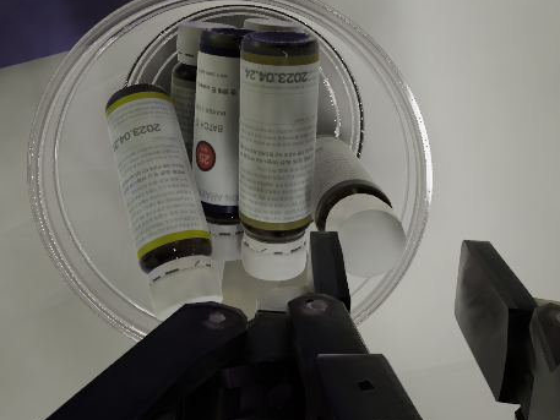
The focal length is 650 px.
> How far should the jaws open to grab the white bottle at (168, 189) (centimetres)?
About 2.4 cm.
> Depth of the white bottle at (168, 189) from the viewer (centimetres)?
About 20.6 cm.
